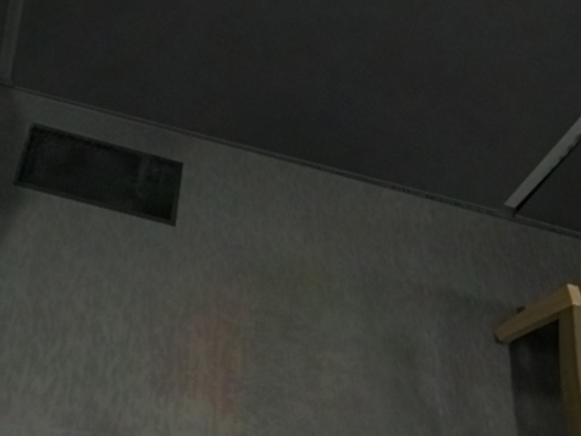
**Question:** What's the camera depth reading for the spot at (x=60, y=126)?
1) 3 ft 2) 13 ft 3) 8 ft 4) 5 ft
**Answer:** 3) 8 ft

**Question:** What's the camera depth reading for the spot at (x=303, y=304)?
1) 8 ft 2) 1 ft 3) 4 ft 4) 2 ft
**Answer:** 1) 8 ft

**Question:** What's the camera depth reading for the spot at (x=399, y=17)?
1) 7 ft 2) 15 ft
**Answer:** 1) 7 ft

